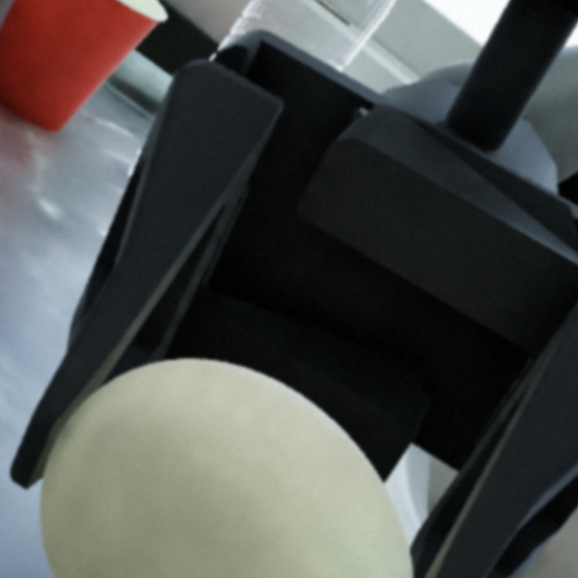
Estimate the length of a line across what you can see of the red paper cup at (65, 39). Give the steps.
Physical size ≈ 6.2 cm
Edge pixels: (14, 1), (111, 74)
Apparent size = sqrt((111 - 14)^2 + (74 - 1)^2) = 121 px
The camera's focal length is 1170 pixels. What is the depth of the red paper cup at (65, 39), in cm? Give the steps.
Distance from the camera = focal length * physical size / apparent size = 1170 * 6.2 / 121 = 60.0 cm
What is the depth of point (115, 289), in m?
0.18
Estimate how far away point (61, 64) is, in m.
0.59
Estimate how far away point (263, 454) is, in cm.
15.1
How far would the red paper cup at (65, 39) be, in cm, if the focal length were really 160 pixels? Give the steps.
Distance from the camera = focal length * physical size / apparent size = 160 * 6.2 / 121 = 8.2 cm
